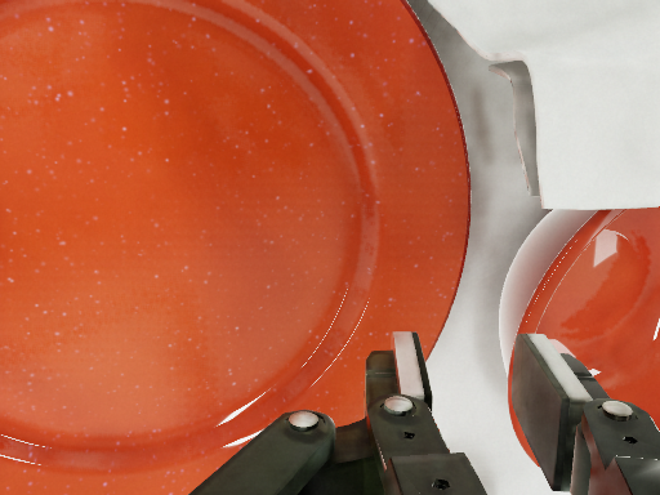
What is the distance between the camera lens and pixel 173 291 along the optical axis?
0.246 meters

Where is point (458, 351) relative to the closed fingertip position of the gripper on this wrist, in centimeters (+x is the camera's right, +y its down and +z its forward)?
(3.1, 2.2, 15.7)

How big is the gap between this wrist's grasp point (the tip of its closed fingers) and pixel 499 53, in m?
0.102

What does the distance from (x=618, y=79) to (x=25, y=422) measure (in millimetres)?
247

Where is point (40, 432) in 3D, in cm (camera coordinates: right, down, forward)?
(-11.5, 7.4, 25.2)

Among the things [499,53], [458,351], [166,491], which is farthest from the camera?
[458,351]

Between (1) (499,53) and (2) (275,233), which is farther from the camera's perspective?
(2) (275,233)

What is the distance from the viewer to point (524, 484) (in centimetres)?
38.2

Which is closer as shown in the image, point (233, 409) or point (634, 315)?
point (233, 409)

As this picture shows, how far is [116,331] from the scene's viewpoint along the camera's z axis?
0.806 feet

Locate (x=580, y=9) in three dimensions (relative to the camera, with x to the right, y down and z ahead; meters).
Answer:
(0.091, -0.087, 0.230)

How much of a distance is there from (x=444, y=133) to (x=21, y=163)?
149 mm

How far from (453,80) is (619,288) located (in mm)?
154

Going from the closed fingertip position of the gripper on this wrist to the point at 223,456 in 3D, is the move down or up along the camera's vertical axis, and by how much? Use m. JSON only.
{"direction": "down", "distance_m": 0.058}

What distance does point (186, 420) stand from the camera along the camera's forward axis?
0.271 meters

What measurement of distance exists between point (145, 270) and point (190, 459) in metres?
0.087

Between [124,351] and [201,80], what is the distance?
110 millimetres

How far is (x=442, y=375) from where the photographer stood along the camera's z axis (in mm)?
328

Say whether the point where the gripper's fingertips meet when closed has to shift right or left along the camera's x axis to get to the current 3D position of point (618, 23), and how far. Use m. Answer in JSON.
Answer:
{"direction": "right", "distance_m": 0.069}

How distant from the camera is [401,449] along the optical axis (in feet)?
0.356

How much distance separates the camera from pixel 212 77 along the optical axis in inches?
8.66

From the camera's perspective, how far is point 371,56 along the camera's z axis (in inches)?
8.70

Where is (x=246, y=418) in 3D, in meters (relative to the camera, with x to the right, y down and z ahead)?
(-0.036, 0.074, 0.275)

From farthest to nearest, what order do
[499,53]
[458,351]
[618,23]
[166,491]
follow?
[458,351], [166,491], [618,23], [499,53]

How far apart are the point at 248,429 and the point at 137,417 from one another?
1.84 inches

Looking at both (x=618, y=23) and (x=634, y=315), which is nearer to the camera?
(x=618, y=23)

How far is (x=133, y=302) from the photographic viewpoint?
243 millimetres
